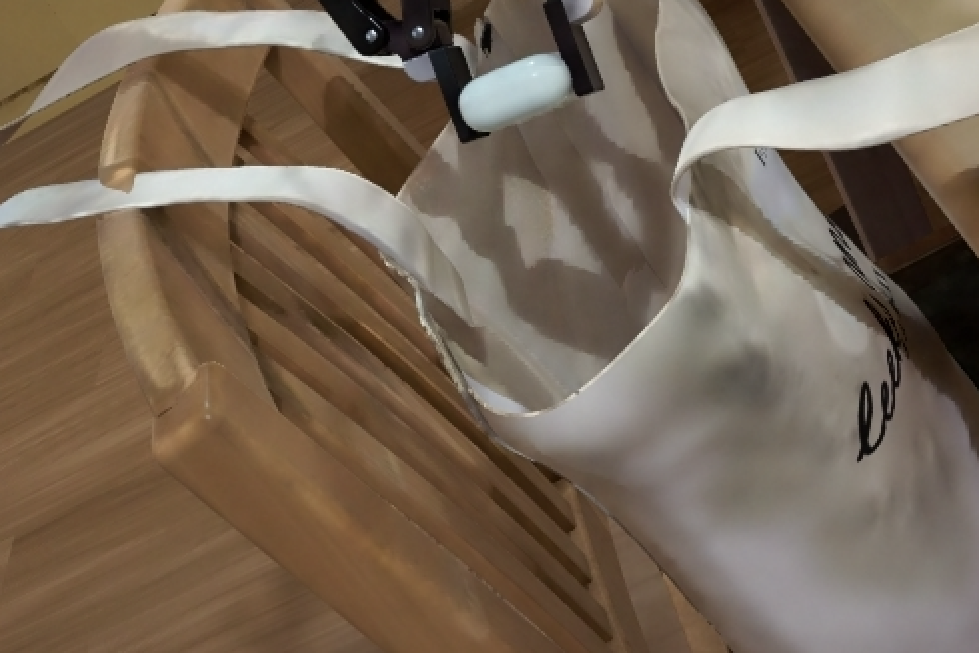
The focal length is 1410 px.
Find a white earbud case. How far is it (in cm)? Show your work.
Pixel: (498, 98)
Edges: (461, 114), (571, 72)
Size in the image = sqrt((571 - 461)^2 + (114 - 72)^2) = 118 px
True size: about 4.4 cm
Distance = focal length * true size / size in the image = 1410 * 4.4 / 118 = 52.6 cm
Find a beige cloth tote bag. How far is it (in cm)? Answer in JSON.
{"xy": [672, 274], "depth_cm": 80.4}
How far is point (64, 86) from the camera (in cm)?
70.2
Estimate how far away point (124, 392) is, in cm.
234.9
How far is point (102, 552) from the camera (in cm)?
202.9
